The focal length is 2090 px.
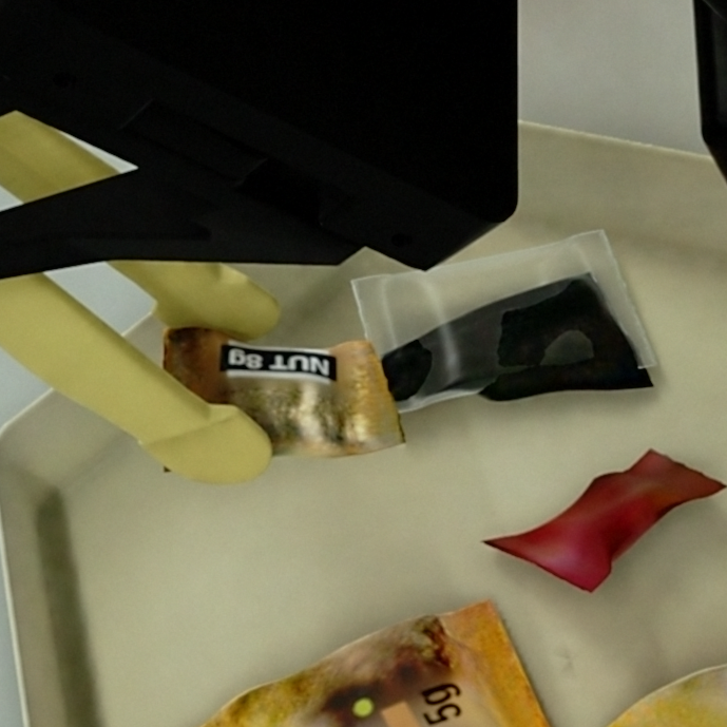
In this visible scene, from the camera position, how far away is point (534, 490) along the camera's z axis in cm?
41.5

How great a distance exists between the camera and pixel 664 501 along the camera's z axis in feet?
1.304

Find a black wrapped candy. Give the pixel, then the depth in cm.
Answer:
[521,295], 42.3 cm

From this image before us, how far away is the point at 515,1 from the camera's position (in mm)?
260

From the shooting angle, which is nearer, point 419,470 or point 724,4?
point 724,4

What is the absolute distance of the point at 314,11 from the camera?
23.6cm

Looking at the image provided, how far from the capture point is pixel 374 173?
23.2 centimetres

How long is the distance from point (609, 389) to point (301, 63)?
0.203 metres

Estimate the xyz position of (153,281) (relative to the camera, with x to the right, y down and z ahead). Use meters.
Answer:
(-0.037, -0.014, 0.366)

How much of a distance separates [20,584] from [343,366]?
0.239 feet

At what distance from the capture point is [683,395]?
1.392 ft

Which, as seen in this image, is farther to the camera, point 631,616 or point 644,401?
point 644,401

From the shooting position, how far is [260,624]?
40.5cm

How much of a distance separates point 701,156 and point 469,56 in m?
0.178

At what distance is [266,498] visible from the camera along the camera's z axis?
0.420 meters

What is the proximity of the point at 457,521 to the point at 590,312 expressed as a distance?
0.165 feet

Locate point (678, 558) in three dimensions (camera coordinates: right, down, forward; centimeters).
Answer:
(6.1, 3.8, 40.4)

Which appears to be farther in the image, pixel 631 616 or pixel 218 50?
pixel 631 616

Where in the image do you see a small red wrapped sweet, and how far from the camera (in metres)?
(585, 534), 0.394 metres
